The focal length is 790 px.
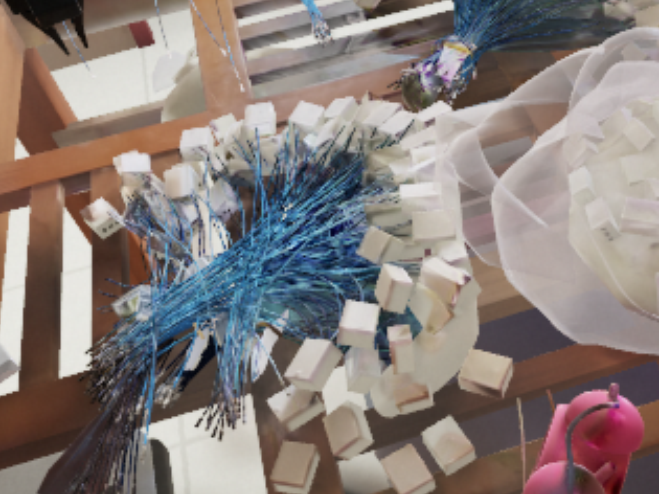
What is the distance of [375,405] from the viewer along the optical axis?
0.565 m

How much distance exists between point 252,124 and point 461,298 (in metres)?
0.306

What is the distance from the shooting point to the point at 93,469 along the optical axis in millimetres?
598

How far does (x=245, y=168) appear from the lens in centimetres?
75.8

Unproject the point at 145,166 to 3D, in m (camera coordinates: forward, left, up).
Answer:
(0.769, 0.165, 0.072)

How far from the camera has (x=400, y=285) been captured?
551 mm

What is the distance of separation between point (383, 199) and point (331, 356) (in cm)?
14.0

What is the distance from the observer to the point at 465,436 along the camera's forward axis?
53.6cm

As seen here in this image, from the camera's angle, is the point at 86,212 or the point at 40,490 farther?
the point at 86,212

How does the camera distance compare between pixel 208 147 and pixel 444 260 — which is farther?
pixel 208 147

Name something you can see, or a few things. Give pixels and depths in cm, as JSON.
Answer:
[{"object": "pink alarm clock", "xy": [559, 488], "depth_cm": 38.2}]

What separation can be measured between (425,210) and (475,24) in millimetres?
303

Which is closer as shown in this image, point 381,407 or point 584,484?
point 584,484

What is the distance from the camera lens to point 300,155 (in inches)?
29.58

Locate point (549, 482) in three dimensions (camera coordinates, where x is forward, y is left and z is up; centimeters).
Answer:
(38.7, -11.2, -12.2)

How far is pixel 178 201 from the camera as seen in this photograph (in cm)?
76.0

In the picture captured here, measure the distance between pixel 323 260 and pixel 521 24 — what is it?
1.217ft

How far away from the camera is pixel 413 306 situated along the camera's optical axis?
0.567 metres
